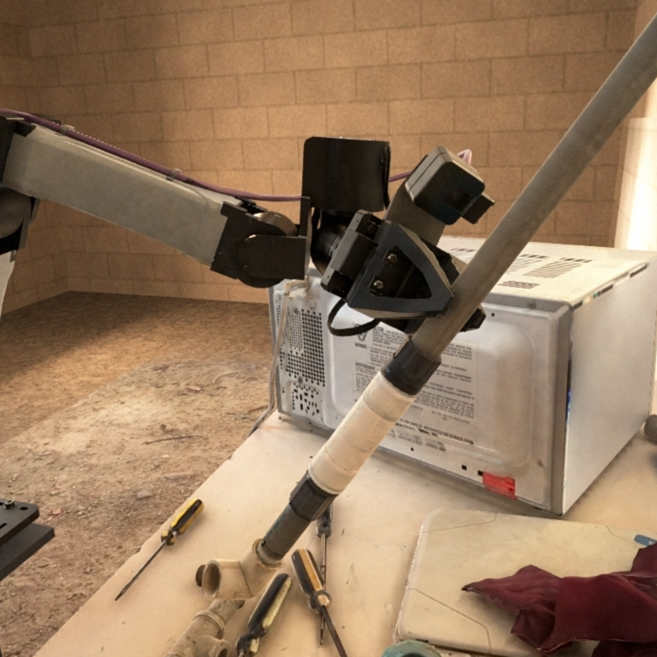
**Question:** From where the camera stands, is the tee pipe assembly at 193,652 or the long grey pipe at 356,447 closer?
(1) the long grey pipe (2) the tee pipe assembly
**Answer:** 1

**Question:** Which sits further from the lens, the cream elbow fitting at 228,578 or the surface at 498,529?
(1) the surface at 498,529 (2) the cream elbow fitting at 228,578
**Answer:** 1

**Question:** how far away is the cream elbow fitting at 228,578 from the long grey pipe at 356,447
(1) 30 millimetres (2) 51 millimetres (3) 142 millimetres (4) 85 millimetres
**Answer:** 3

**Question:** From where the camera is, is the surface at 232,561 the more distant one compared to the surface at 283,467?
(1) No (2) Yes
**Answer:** 1

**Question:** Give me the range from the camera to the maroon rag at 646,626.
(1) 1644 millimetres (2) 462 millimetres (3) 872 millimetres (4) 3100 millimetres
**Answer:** 2

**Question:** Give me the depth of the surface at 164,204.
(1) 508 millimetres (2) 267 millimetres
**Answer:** 1

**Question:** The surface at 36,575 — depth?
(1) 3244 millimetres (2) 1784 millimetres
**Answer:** 2

